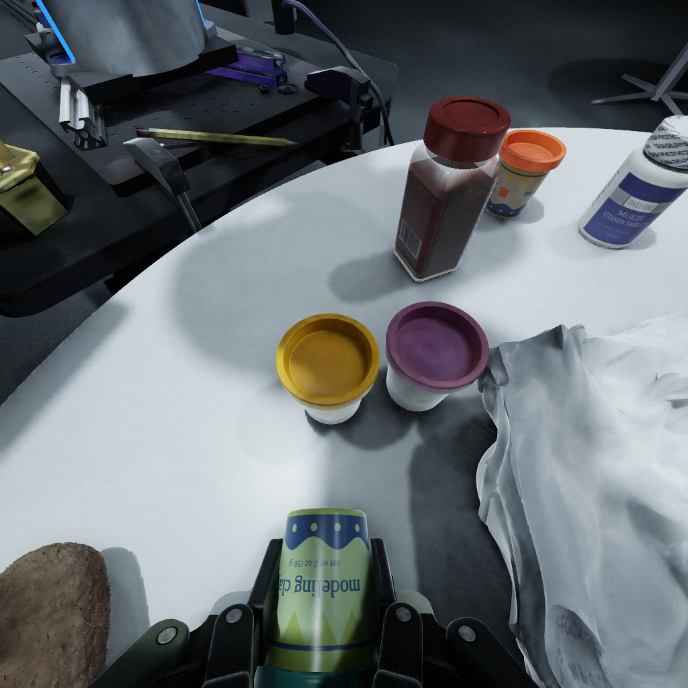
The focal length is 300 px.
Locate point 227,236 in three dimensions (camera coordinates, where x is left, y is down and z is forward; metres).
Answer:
(0.105, -0.097, 0.270)

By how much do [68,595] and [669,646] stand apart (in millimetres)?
250

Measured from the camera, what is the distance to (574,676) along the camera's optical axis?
101 millimetres

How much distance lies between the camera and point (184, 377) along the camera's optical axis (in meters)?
0.200

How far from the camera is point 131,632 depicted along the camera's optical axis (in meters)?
0.136

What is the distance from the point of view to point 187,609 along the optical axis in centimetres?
14.0

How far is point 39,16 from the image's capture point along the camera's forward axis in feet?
0.951

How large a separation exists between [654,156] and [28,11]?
33.66 inches

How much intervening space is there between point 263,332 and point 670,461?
0.259m

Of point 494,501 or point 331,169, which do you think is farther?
point 331,169

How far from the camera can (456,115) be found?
161 millimetres

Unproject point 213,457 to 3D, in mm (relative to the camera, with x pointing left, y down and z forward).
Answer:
(76, 66, 174)

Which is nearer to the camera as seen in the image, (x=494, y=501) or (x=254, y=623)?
(x=254, y=623)

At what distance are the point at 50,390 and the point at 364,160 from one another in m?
0.347

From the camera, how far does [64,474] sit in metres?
0.169

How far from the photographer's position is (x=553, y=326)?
22.0 cm

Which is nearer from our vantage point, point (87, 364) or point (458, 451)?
point (458, 451)
